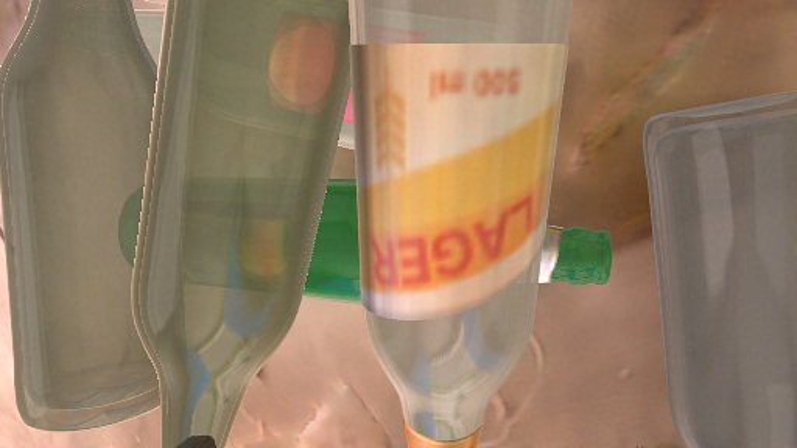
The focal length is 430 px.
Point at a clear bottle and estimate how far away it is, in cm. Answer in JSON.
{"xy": [436, 109], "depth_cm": 12.2}
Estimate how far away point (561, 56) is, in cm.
12.8
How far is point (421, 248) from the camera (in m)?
0.139
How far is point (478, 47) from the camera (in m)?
0.115
